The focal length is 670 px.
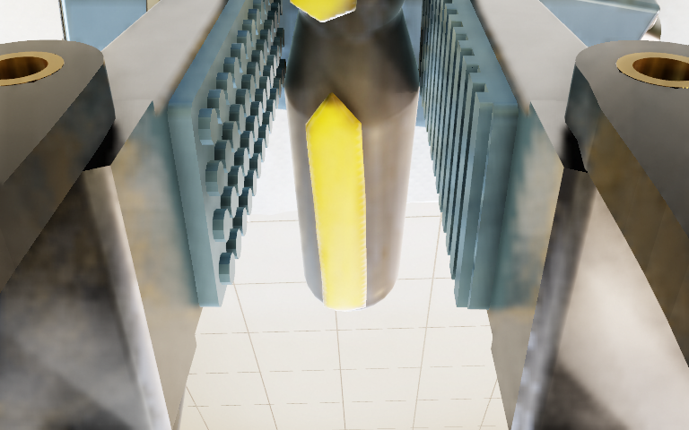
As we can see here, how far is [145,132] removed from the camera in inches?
1.91

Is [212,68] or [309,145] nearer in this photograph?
[212,68]

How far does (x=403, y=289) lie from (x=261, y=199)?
150.6 cm

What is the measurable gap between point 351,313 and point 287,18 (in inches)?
67.46

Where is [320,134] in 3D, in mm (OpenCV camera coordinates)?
(-4, -13, 104)

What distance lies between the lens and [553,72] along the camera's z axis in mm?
56

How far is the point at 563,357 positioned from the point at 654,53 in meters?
0.022

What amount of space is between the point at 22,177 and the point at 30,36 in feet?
0.613

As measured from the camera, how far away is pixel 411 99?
109 mm

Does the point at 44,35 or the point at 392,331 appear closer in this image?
the point at 44,35

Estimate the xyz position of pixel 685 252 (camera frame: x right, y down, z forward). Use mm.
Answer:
(14, 2, 27)

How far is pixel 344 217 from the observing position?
0.122 metres

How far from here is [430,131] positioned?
0.304ft

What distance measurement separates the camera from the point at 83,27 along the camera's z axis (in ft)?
0.452

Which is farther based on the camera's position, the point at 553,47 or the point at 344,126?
the point at 344,126

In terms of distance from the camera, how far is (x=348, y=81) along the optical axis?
100 mm

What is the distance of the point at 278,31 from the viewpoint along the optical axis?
0.107 metres

